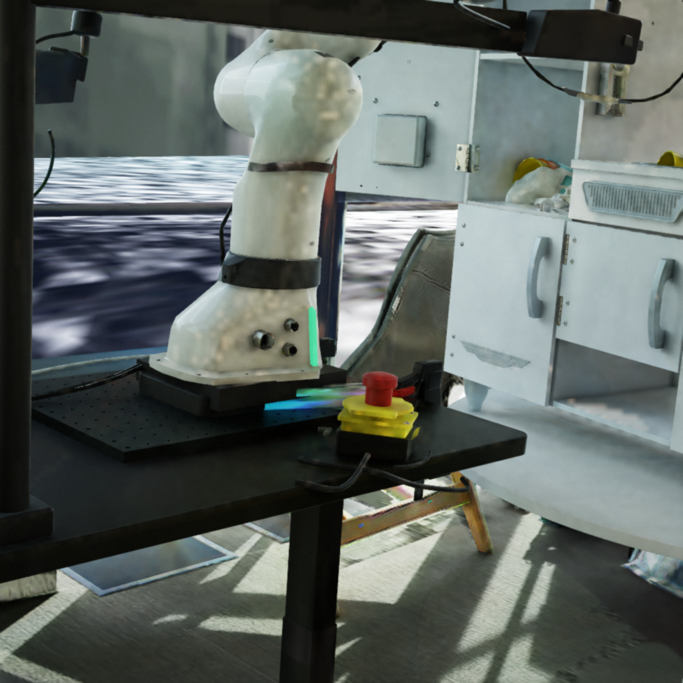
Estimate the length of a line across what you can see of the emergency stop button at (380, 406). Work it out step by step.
Real span ≈ 9.6 cm
Opposite edges: (374, 458), (385, 372)
Apparent span = √((385 - 374)² + (458 - 372)²) = 87 px
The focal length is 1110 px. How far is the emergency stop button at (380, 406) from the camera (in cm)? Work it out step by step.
Distance from the camera = focal length × real span / apparent span = 1110 × 9.6 / 87 = 122.5 cm
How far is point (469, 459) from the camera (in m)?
1.299
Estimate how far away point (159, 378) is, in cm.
135.0
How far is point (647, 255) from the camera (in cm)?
156.4
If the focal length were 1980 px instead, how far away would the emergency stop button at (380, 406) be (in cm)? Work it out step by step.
Distance from the camera = focal length × real span / apparent span = 1980 × 9.6 / 87 = 218.5 cm
